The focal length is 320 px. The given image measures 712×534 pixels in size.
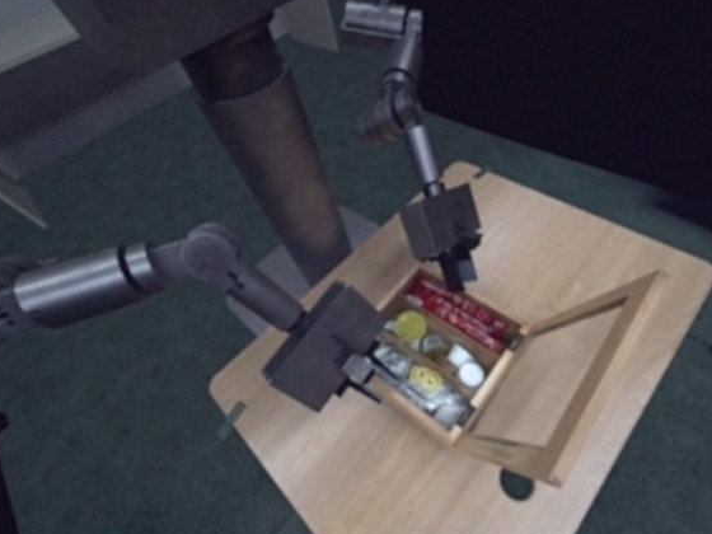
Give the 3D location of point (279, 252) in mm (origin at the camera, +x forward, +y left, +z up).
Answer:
(1171, 259, 45)

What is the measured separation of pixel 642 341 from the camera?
1.634 feet

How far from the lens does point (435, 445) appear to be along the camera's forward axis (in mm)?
478

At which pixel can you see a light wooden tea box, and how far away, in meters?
(575, 356), 0.313 meters

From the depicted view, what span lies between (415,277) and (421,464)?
1.042ft

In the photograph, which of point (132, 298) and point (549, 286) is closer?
point (132, 298)

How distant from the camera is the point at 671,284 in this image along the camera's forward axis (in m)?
0.55

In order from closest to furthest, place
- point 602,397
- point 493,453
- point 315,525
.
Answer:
1. point 602,397
2. point 493,453
3. point 315,525

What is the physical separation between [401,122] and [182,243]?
346 millimetres

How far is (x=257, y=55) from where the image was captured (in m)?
0.49

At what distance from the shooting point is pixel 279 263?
3.734 feet

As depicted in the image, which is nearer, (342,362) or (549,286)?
(342,362)

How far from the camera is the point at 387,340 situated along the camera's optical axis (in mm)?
570

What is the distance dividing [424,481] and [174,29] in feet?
2.15

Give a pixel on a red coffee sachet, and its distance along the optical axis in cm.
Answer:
(448, 313), 53.1 cm

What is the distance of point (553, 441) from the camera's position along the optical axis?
0.766 feet

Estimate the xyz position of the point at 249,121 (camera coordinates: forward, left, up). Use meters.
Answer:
(0.526, 0.154, 0.214)

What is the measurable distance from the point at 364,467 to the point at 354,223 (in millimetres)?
839

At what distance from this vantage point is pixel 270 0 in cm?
45.4
